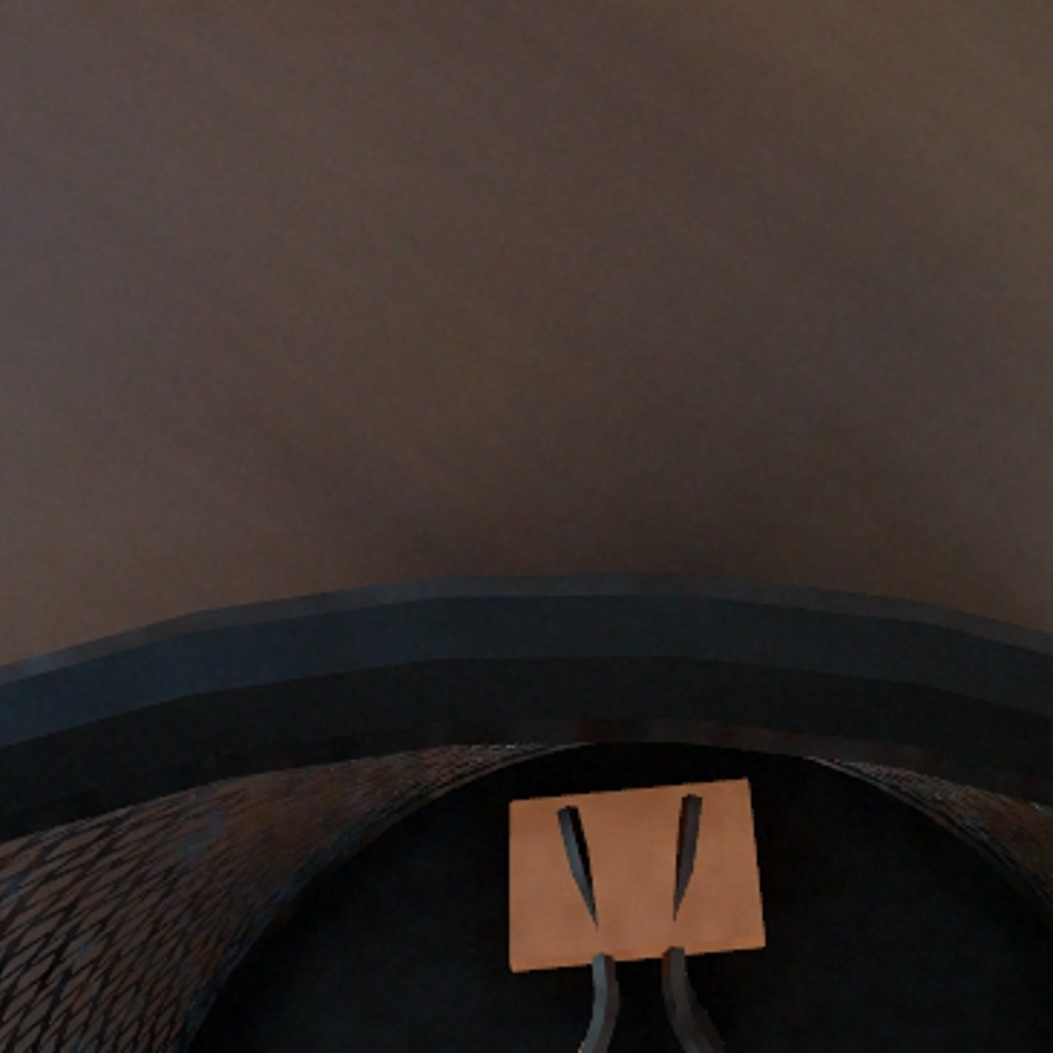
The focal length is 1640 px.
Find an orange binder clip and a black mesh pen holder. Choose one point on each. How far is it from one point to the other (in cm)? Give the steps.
Orange binder clip: pixel (657, 904), depth ≈ 12.4 cm
Black mesh pen holder: pixel (366, 971), depth ≈ 13.1 cm
Difference across the image ≈ 2.4 cm
Depth difference = 13.1 − 12.4 = 0.7 cm
Straight-line distance = √(difference across the image² + depth difference²) = √(2.4² + 0.7²) = 2.5 cm
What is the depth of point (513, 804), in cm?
13.0
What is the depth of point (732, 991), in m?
0.131
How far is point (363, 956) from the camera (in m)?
0.131
